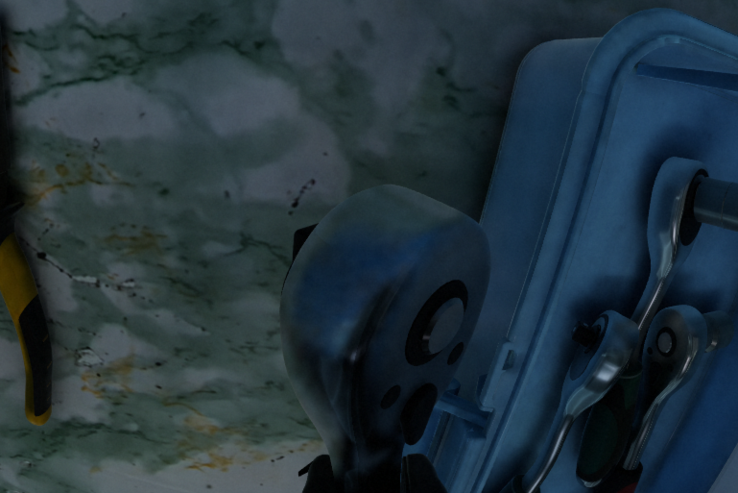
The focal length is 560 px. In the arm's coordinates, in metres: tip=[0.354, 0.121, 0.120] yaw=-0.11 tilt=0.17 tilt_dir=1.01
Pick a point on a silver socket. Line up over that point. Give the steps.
Silver socket: at (726, 211)
Going straight down, the gripper lands at: (341, 259)
Error right in the picture ≈ 0.128 m
Error up in the picture ≈ 0.024 m
Picture right, in the arm's axes = (cos(yaw), sin(yaw)) = (cos(-0.11), sin(-0.11)) = (0.994, -0.110)
Picture up, in the arm's axes = (-sin(yaw), cos(yaw)) = (0.110, 0.994)
Move = error right * picture right + error up * picture up = 0.128 * (0.994, -0.110) + 0.024 * (0.110, 0.994) = (0.130, 0.010) m
Target = tip + move = (0.354, 0.121) + (0.130, 0.010) = (0.484, 0.131) m
Length of the move = sqrt(0.130^2 + 0.010^2) = 0.130 m
Already lined up (within 0.02 m)? 0.130 >= 0.02, so no
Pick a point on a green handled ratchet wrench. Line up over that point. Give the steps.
Green handled ratchet wrench: at (582, 380)
Going straight down, the gripper lands at: (341, 259)
Error right in the picture ≈ 0.087 m
Error up in the picture ≈ -0.044 m
Picture right, in the arm's axes = (cos(yaw), sin(yaw)) = (cos(-0.11), sin(-0.11)) = (0.994, -0.110)
Picture up, in the arm's axes = (-sin(yaw), cos(yaw)) = (0.110, 0.994)
Move = error right * picture right + error up * picture up = 0.087 * (0.994, -0.110) + (-0.044) * (0.110, 0.994) = (0.082, -0.053) m
Target = tip + move = (0.354, 0.121) + (0.082, -0.053) = (0.436, 0.068) m
Length of the move = sqrt(0.082^2 + (-0.053)^2) = 0.098 m
Already lined up (within 0.02 m)? 0.098 >= 0.02, so no
